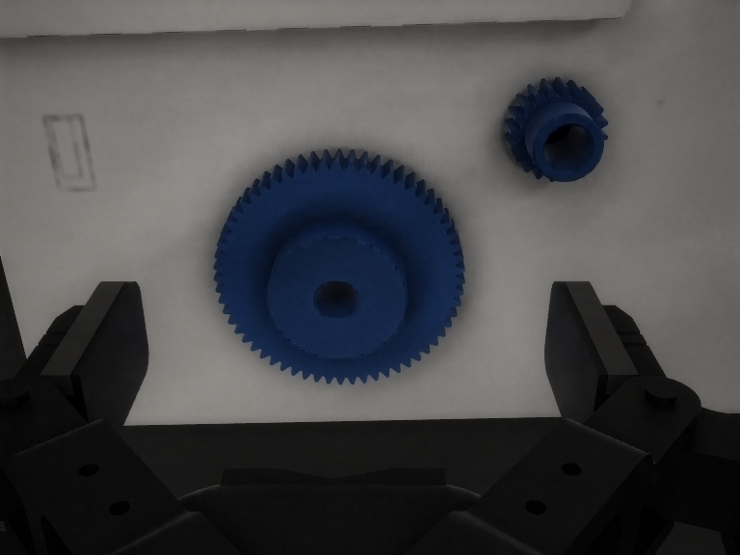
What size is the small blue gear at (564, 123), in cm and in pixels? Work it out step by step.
Physical size ≈ 2.2 cm
Edges: (520, 163), (593, 97)
Size in pixels = sqrt((593 - 520)^2 + (163 - 97)^2) = 98 px
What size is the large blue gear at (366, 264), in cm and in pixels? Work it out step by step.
Physical size ≈ 6.2 cm
Edges: (213, 277), (463, 256)
Size in pixels = sqrt((463 - 213)^2 + (277 - 256)^2) = 251 px
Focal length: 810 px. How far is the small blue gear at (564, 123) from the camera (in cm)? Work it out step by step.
Depth = focal length * physical size / size in pixels = 810 * 2.2 / 98 = 18.2 cm
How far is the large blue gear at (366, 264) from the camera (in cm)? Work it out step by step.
Depth = focal length * physical size / size in pixels = 810 * 6.2 / 251 = 20.0 cm
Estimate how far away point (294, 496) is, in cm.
10.7
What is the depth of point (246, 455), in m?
0.247
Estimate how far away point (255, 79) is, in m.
0.190
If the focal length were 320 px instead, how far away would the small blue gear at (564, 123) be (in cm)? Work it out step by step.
Depth = focal length * physical size / size in pixels = 320 * 2.2 / 98 = 7.2 cm
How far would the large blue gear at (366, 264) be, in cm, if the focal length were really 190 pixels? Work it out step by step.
Depth = focal length * physical size / size in pixels = 190 * 6.2 / 251 = 4.7 cm
